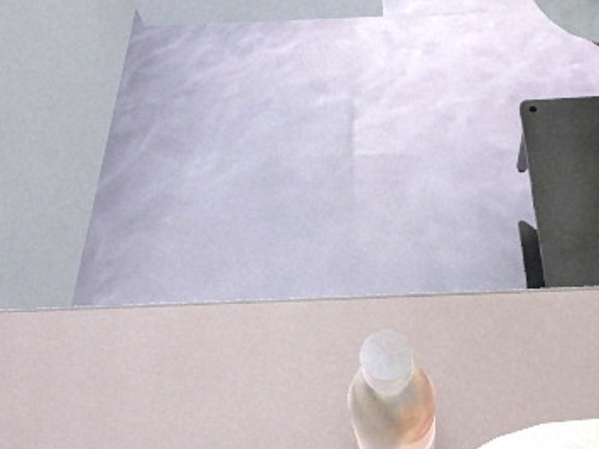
less depth (the spot at pixel (540,446) vs the small bottle at (393,380)): The spot at pixel (540,446)
est. distance the spot at pixel (535,152) to the small bottle at (393,380): 901 millimeters
distance between the spot at pixel (547,227) and the spot at pixel (545,196): 51 millimeters
depth reading for the spot at pixel (535,152): 1148 millimeters
the spot at pixel (545,196) depth: 1106 millimeters
camera range to the spot at pixel (557,215): 1088 millimeters
camera depth of the spot at pixel (581,248): 1055 millimeters
the spot at pixel (358,377) depth from viewpoint: 361 millimeters
